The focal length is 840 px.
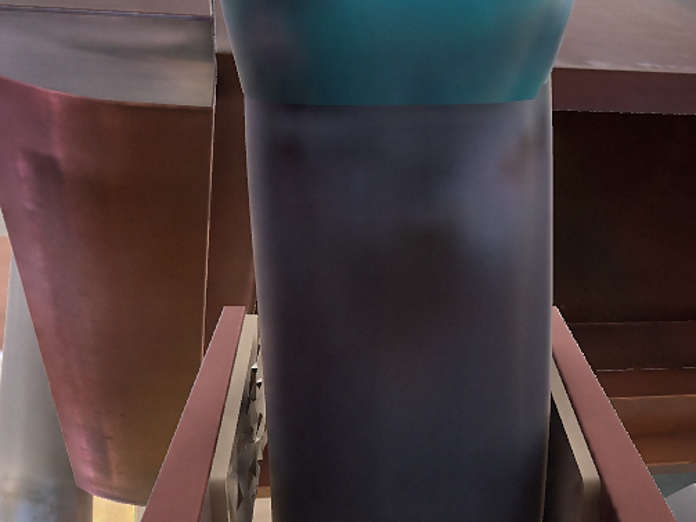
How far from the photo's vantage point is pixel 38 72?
213 mm

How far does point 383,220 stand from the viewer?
91mm

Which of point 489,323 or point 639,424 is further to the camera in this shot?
point 639,424

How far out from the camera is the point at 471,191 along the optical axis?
91 millimetres

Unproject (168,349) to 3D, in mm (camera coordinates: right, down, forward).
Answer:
(-67, 33, 316)

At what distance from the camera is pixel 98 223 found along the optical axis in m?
0.252

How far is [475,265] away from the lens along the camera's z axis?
93 mm

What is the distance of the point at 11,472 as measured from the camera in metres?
0.494

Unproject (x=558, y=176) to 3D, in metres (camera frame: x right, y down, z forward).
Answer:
(0.153, -0.062, 0.614)

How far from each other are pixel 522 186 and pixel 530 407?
0.028 metres

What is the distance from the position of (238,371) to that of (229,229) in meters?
0.178

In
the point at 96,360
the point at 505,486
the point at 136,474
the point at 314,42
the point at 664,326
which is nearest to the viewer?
the point at 314,42

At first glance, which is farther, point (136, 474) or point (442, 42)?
point (136, 474)

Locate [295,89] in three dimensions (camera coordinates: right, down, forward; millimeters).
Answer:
(-5, -18, 86)

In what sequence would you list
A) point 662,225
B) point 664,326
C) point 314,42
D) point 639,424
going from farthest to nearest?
point 662,225, point 664,326, point 639,424, point 314,42

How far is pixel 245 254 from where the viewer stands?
1.001 feet

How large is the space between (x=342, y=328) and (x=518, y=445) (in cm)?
2.7

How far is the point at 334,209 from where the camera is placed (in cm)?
9.0

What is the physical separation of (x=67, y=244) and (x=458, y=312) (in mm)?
196

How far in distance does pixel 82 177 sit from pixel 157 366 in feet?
0.362

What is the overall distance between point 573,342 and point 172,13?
15.8 centimetres

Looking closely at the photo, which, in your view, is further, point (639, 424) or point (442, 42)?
point (639, 424)

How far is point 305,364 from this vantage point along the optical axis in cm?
9.7
